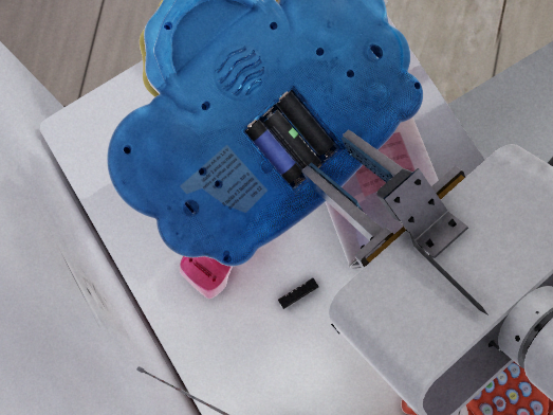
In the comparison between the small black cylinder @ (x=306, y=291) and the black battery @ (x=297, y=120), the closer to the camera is the black battery.
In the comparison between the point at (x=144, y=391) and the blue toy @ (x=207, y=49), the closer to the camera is the blue toy @ (x=207, y=49).
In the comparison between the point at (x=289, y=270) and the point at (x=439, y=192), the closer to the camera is the point at (x=439, y=192).
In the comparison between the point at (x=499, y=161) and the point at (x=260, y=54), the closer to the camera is the point at (x=499, y=161).
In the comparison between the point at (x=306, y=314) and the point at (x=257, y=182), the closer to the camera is the point at (x=257, y=182).
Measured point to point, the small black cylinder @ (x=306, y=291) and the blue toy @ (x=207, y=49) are 0.509 metres apart.
